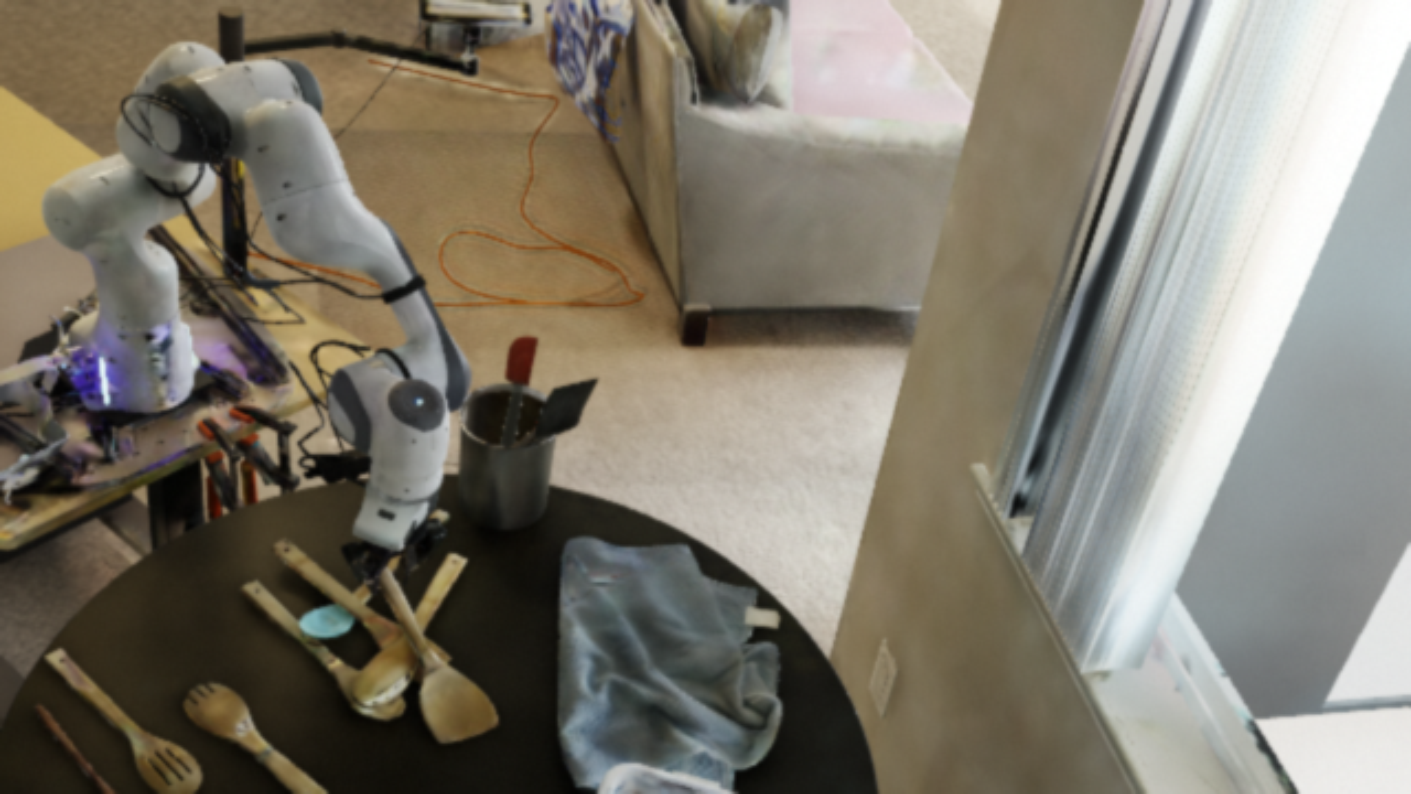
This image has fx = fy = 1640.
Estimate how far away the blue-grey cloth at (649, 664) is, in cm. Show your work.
Physical span ≈ 28.8 cm
Edges: (558, 664), (778, 664)
Apparent span = 778 − 558 = 220 px
Distance from the camera = focal length × physical span ÷ apparent span = 1640 × 28.8 ÷ 220 = 214.7 cm
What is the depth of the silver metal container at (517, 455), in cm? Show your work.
Physical span ≈ 13.1 cm
Edges: (459, 457), (553, 455)
Apparent span = √((553 − 459)² + (457 − 455)²) = 94 px
Distance from the camera = focal length × physical span ÷ apparent span = 1640 × 13.1 ÷ 94 = 228.6 cm
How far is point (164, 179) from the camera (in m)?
2.17
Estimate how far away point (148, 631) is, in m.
2.09
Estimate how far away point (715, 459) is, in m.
3.74
